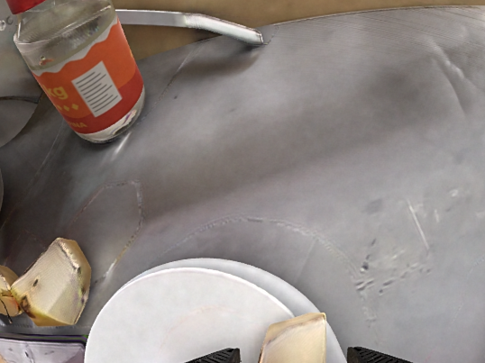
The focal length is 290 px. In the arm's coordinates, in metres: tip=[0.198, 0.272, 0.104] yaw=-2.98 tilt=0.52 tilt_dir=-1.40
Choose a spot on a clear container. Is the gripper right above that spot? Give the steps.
Clear container: pixel (112, 90)
Spot straight below the gripper: (293, 349)
Error right in the picture ≈ -0.157 m
Error up in the picture ≈ 0.182 m
Picture right, in the arm's axes = (cos(yaw), sin(yaw)) = (cos(-2.98), sin(-2.98)) = (-0.987, -0.161)
Picture up, in the arm's axes = (-sin(yaw), cos(yaw)) = (0.161, -0.987)
Move = error right × picture right + error up × picture up = -0.157 × (-0.987, -0.161) + 0.182 × (0.161, -0.987) = (0.184, -0.154) m
Target = tip + move = (0.198, 0.272) + (0.184, -0.154) = (0.382, 0.118) m
Length of the move = √(0.184² + (-0.154)²) = 0.240 m
Lined up (within 0.02 m)? 0.240 ≥ 0.02, so no
